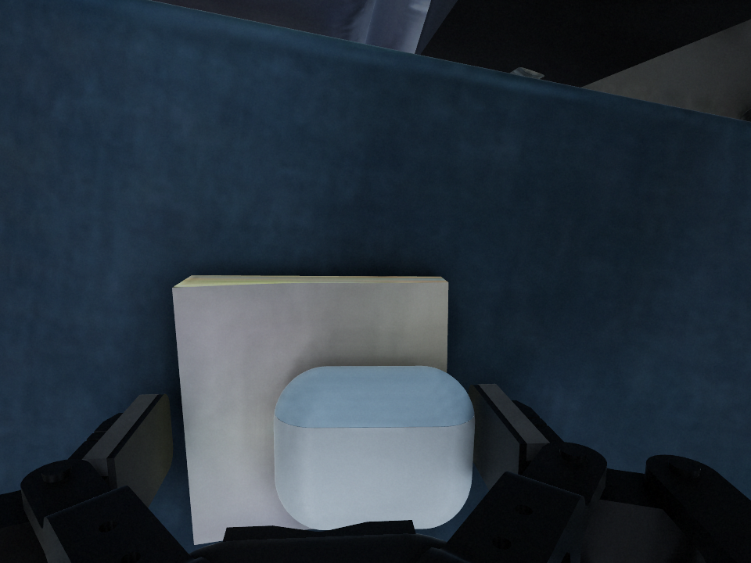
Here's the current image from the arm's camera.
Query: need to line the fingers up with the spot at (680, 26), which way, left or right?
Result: Right.
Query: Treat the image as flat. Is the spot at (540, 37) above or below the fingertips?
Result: Above.
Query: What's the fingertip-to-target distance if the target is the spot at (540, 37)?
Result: 34.4 centimetres.
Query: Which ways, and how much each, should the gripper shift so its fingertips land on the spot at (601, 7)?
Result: Right by 16.9 centimetres, then up by 17.3 centimetres, then forward by 17.7 centimetres.
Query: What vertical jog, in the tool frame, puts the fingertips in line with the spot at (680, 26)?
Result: Up by 16.0 centimetres.
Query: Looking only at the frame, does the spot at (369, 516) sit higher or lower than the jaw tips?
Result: Lower.
